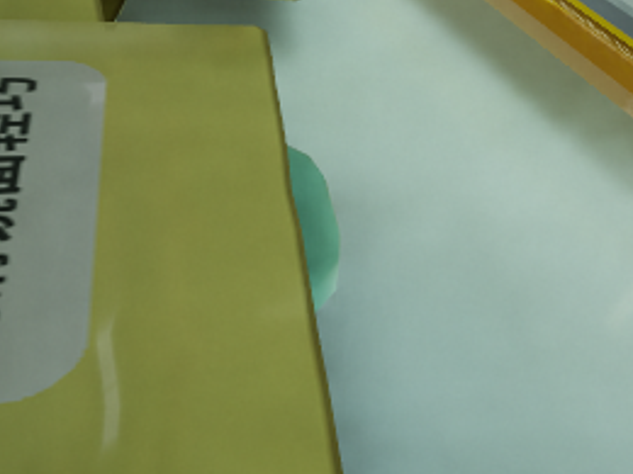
**Give the depth of the spot at pixel column 181, row 74 relative to the camera. [millimetres]**
76 mm

**the camera and the spot at pixel column 64, row 273 less than 140 mm apart?**
Yes

**distance camera the spot at pixel column 254, row 217
[millimetres]**
67 mm

**How distant is the spot at pixel column 49, row 25 from the spot at pixel column 254, row 217 (millimetres)?**
33 mm

